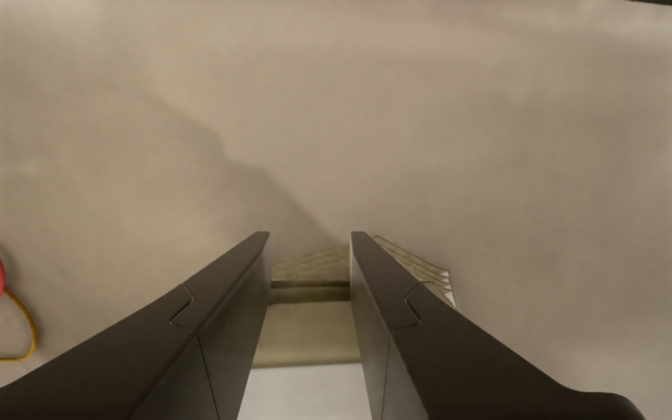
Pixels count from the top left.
distance from camera to the yellow rubber band at (10, 294)? Answer in inches. Leave out the unit.
7.1
Need depth of the surface at (631, 364) from the camera. Answer in inches. Leave out the unit.
8.5
how far between the yellow rubber band at (10, 294) and the surface at (631, 364)
Answer in inches. Leave out the unit.
10.3
whether the surface at (473, 298) is farther from the viewer than the surface at (173, 96)
Answer yes or no.
Yes.
Is the separation between the surface at (486, 239) and the camera under 10 in? Answer yes or no.
Yes.
Compared with the surface at (261, 395), is the surface at (198, 313) closer to the camera? Answer yes or no.
Yes.
